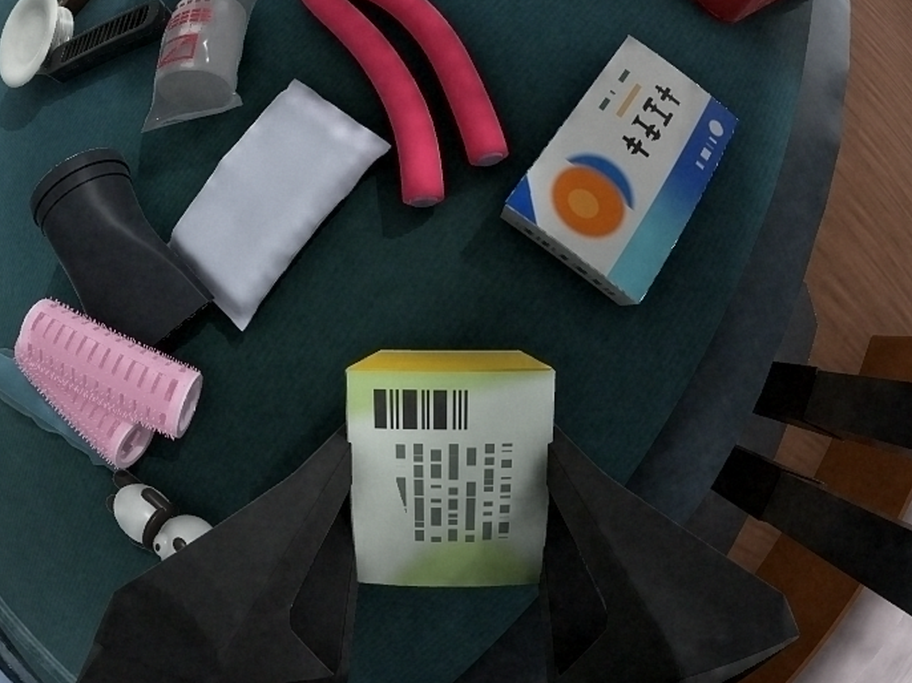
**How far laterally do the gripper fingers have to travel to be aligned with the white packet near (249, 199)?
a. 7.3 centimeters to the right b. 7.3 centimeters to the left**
b

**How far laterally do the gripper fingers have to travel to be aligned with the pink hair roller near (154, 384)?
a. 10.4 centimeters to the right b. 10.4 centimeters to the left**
b

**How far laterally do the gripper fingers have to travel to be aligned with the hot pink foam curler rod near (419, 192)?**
1.0 centimeters to the left

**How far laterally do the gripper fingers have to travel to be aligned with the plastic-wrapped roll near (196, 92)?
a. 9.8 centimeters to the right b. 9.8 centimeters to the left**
b

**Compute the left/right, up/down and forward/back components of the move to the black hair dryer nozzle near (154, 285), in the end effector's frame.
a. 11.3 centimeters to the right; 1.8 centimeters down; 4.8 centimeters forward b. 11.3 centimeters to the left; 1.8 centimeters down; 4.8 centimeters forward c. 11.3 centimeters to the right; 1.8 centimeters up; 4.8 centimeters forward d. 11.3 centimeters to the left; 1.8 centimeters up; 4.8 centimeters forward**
d

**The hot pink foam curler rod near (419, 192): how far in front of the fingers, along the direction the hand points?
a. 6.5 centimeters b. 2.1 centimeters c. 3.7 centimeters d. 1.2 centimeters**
a

